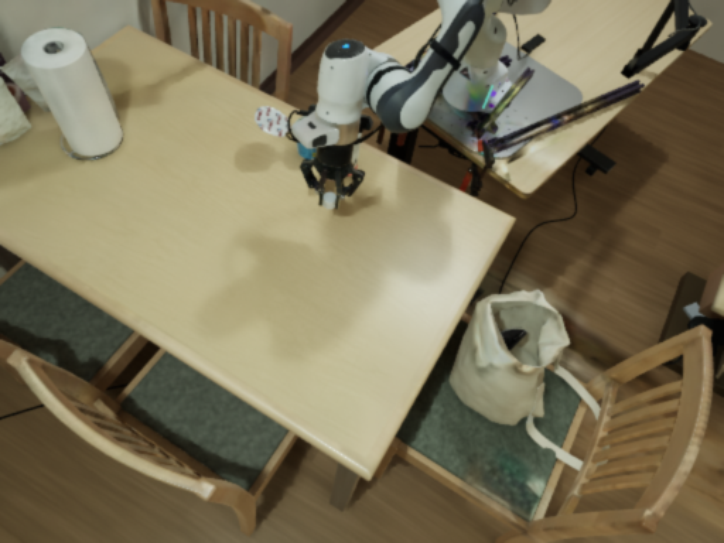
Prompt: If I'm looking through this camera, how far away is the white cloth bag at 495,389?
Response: Roughly 136cm

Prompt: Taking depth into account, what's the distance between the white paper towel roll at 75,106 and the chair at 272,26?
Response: Roughly 64cm

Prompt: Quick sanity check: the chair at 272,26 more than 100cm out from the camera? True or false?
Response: True

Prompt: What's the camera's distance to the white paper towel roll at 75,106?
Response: Roughly 126cm

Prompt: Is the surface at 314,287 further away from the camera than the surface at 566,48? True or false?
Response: False

